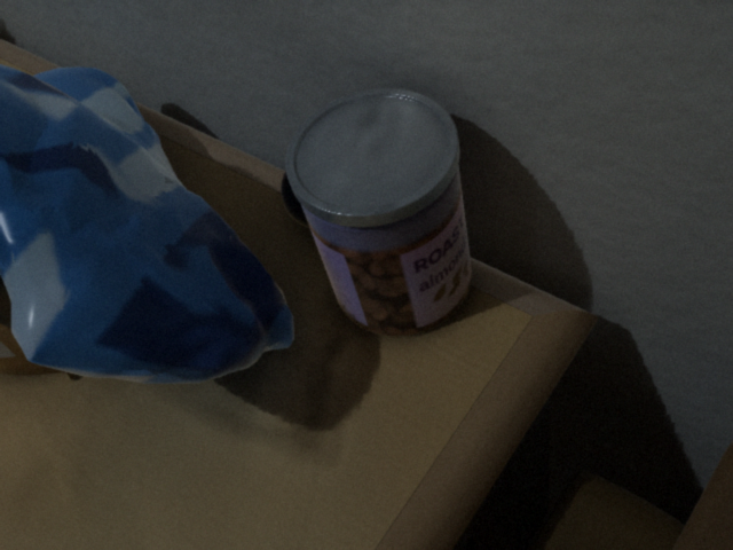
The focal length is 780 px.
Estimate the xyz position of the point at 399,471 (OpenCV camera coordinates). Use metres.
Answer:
(0.017, 0.102, 0.405)

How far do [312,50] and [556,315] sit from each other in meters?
0.210

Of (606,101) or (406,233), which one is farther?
(406,233)

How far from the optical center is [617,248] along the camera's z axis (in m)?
0.426

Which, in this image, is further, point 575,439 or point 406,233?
point 575,439

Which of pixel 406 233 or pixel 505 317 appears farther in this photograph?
pixel 505 317

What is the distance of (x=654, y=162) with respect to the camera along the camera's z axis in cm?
36.2

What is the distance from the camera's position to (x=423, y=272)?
1.328ft

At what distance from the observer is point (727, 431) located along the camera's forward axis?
0.499 m

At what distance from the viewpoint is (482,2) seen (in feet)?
1.157

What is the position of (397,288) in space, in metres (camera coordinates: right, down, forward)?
(0.017, 0.007, 0.410)

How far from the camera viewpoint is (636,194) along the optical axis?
1.265ft

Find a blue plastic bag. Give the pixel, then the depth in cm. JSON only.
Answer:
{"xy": [181, 275], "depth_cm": 36.1}

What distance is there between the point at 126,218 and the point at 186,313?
54 mm

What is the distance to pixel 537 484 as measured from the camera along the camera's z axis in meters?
0.614

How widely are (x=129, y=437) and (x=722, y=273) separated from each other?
0.332m

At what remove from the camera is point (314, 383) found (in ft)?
1.458

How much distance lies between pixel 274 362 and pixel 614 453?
0.319 meters
